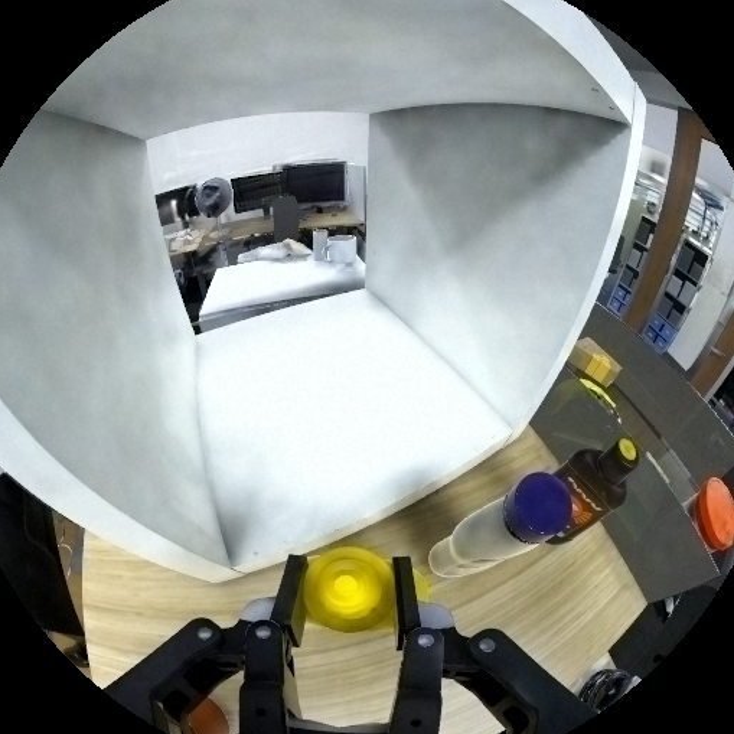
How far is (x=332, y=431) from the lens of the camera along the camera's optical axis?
1.016ft

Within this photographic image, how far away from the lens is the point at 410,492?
0.258m

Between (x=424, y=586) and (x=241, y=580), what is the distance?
207 mm

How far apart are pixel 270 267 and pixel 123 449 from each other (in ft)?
2.828

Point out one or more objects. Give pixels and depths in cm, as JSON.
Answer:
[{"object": "white bottle", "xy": [486, 540], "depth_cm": 14.1}]

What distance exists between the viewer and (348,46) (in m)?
0.087

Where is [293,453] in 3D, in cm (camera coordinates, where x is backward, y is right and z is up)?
(-28.7, -7.8, -9.1)

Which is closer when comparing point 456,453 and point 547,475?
point 547,475

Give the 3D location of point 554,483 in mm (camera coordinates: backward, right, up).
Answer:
(-131, 108, -67)

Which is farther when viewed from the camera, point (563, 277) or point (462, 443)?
point (462, 443)

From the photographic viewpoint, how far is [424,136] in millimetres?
268

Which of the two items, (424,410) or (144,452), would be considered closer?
(144,452)

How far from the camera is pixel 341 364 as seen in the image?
0.392 metres

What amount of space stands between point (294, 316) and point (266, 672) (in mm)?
478

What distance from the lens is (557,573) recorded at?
20.8cm

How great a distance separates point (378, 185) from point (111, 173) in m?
0.371

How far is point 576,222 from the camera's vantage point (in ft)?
0.550

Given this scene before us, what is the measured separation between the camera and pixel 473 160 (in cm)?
22.9
